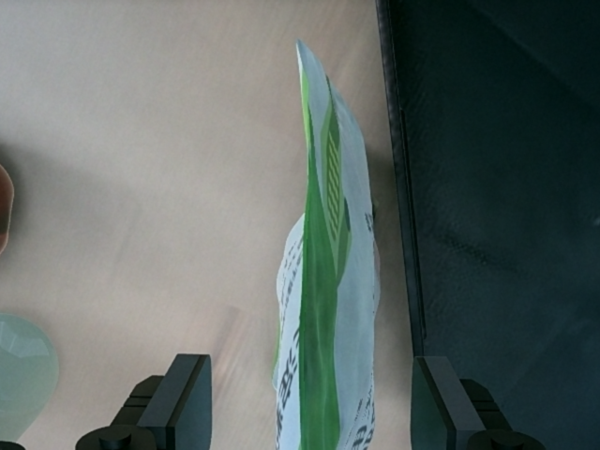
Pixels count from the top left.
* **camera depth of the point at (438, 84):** 12 in
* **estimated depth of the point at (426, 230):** 13 in
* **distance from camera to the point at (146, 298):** 13 in
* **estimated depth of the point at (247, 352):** 13 in
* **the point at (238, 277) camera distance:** 13 in
